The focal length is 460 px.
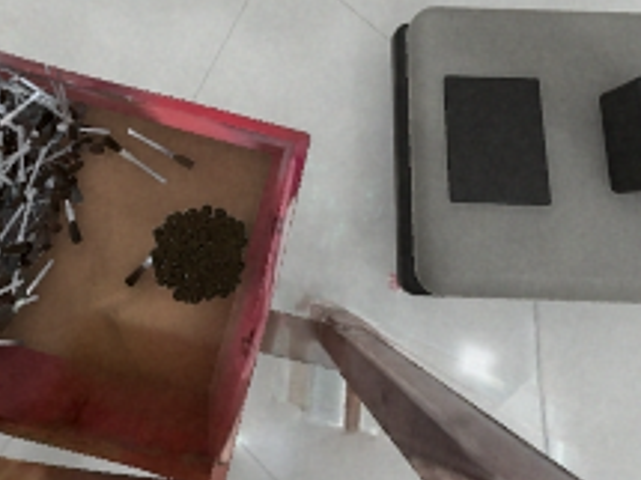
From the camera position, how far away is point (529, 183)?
28.07 inches

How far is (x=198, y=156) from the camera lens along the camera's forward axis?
331 mm

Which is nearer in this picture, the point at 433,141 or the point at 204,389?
the point at 204,389

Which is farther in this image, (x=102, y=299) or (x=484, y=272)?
(x=484, y=272)

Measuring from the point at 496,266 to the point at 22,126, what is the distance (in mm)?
631

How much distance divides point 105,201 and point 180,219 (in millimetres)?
90

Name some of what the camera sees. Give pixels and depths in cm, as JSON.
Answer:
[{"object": "red tray", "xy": [87, 359], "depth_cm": 33.0}]

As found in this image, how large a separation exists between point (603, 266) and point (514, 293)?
0.133 metres

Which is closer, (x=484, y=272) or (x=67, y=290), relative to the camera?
(x=67, y=290)

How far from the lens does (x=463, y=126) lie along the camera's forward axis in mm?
701

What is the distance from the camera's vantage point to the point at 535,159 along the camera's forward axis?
0.714 metres

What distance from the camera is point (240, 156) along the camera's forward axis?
0.335m

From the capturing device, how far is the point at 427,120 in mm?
712

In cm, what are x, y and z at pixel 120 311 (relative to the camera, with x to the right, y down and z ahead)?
(-14.7, 4.5, 33.2)

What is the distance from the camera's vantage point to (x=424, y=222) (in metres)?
0.721

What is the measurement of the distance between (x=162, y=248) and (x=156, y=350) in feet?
0.306

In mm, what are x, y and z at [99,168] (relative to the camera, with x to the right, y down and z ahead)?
(-169, -58, 323)

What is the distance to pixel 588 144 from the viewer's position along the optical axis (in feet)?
2.399
